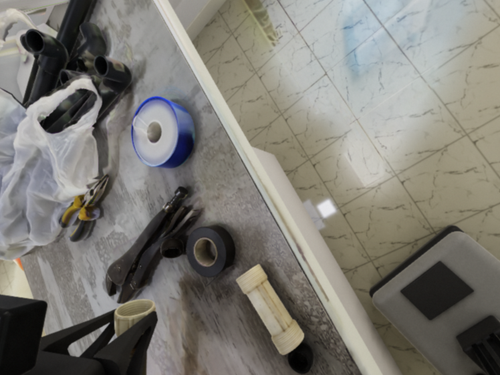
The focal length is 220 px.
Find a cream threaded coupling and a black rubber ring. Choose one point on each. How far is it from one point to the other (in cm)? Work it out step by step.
Cream threaded coupling: at (253, 281), depth ≈ 23.1 cm
Black rubber ring: at (304, 347), depth ≈ 23.3 cm
Offset in the image plane ≈ 8.8 cm
Depth offset = 23.3 − 23.1 = 0.2 cm
Straight-line distance = √(offset in the image plane² + depth offset²) = √(8.8² + 0.2²) = 8.8 cm
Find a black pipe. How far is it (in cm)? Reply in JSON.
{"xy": [113, 83], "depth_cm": 31.0}
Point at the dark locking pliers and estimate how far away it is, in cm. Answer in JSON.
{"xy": [123, 271], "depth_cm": 33.4}
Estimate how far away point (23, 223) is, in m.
0.393
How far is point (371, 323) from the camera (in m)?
1.140
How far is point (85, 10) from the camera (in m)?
0.345
